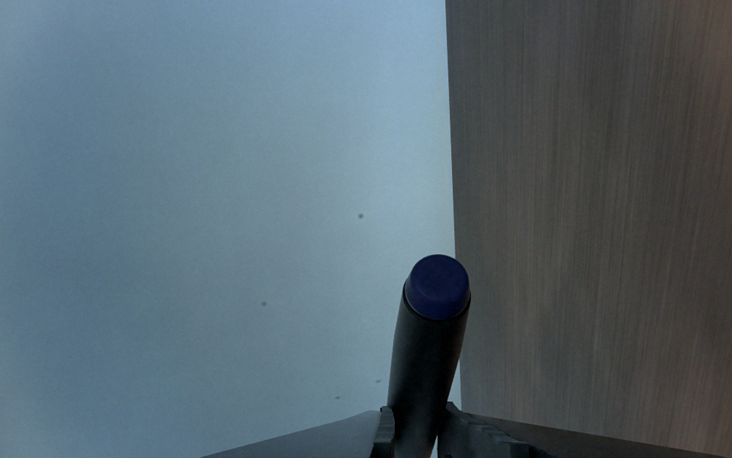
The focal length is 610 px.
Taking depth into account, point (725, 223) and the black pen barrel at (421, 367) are 144 mm apart.
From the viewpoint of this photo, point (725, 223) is 198 mm away.
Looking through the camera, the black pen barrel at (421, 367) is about 103 mm away.
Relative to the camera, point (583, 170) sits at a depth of 284 mm.
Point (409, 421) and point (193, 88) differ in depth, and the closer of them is point (409, 421).
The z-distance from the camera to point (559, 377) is 355 mm.
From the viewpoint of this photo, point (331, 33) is 442 mm away.
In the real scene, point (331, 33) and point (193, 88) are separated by 107 mm, point to point.
